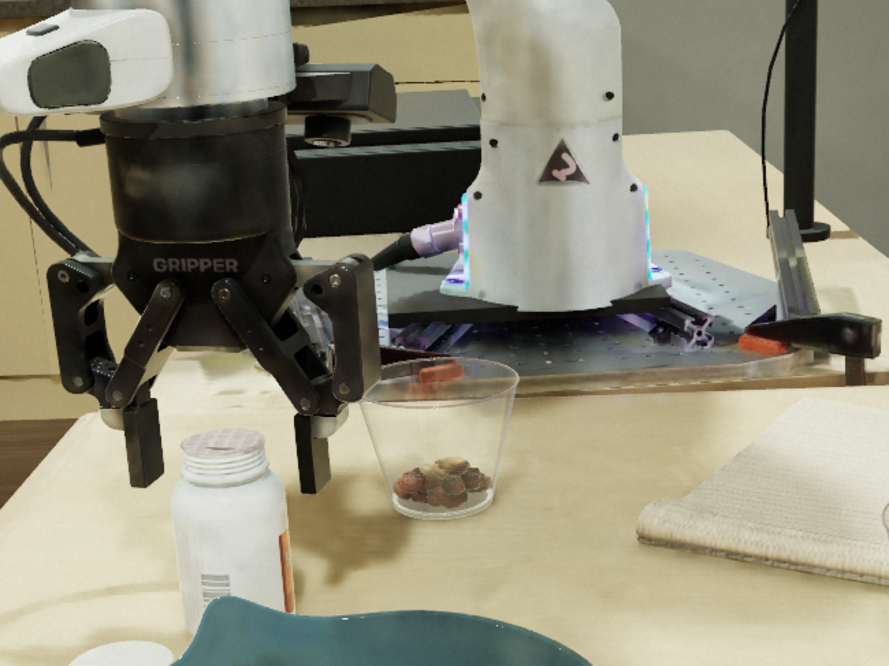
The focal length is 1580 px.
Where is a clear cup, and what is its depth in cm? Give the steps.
Location: (454, 427)
Edge pixels: (364, 419), (503, 450)
Apparent span = √((503 - 364)² + (450 - 419)²) = 142 px
Actual span ≈ 7.5 cm
Distance from the camera = focal length · actual span / apparent span = 1580 · 7.5 / 142 = 83.5 cm
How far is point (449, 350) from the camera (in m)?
1.228
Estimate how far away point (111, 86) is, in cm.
60.6
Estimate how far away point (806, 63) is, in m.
1.558
